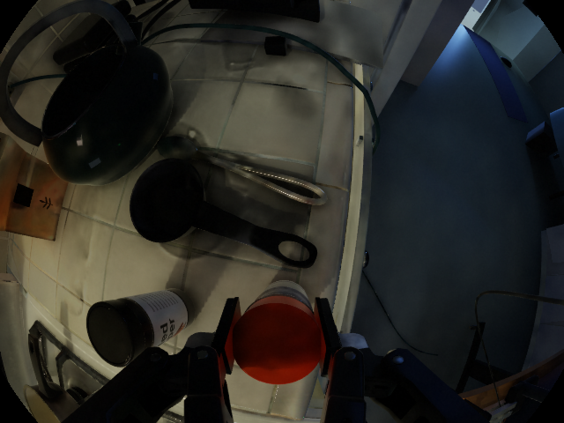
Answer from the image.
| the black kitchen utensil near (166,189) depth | 22.2 centimetres |
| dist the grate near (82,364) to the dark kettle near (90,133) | 31.7 centimetres |
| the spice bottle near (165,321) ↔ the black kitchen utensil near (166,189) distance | 14.2 centimetres |
